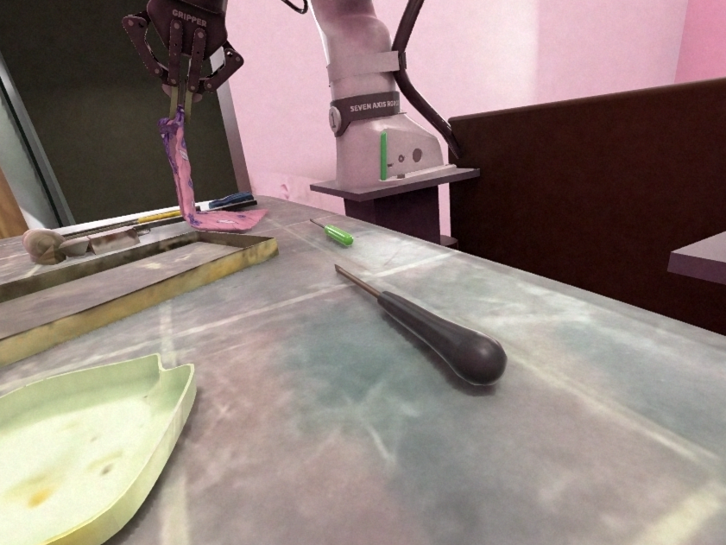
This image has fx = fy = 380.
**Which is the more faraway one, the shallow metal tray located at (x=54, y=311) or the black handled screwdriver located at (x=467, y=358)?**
the shallow metal tray

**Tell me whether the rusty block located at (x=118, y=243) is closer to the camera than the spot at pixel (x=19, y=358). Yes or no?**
no

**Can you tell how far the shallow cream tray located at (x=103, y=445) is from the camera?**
~0.135 m

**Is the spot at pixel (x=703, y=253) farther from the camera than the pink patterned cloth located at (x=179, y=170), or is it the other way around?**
the pink patterned cloth located at (x=179, y=170)

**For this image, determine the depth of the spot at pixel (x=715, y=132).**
~0.379 m

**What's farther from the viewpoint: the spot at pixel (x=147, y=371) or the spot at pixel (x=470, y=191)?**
the spot at pixel (x=470, y=191)

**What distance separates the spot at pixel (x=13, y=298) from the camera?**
~0.322 m

